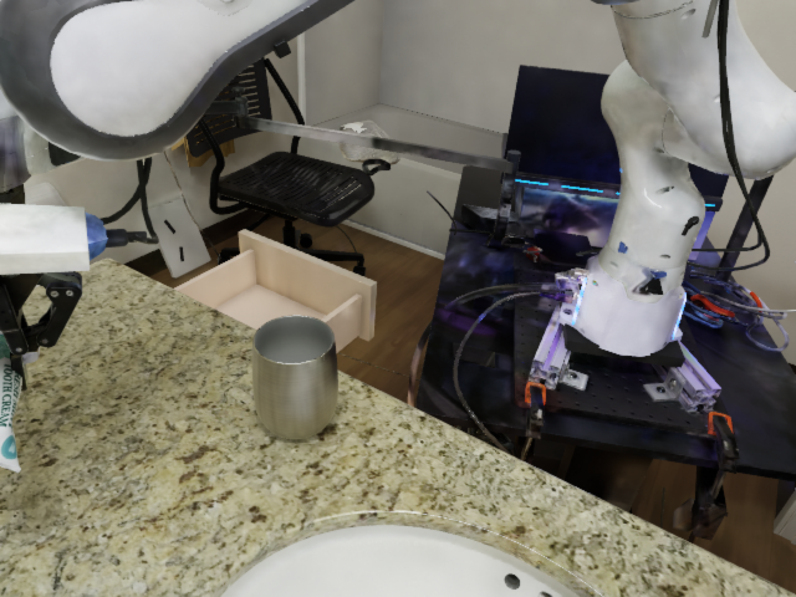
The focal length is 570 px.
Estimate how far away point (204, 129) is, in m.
1.876
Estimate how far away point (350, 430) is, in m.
0.613
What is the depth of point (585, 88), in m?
1.134
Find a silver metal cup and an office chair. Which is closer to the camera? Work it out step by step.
Silver metal cup: at (307, 367), depth ≈ 53.6 cm
Office chair: at (285, 187), depth ≈ 207.8 cm
Comparison: 53.6 < 207.8
Answer: silver metal cup
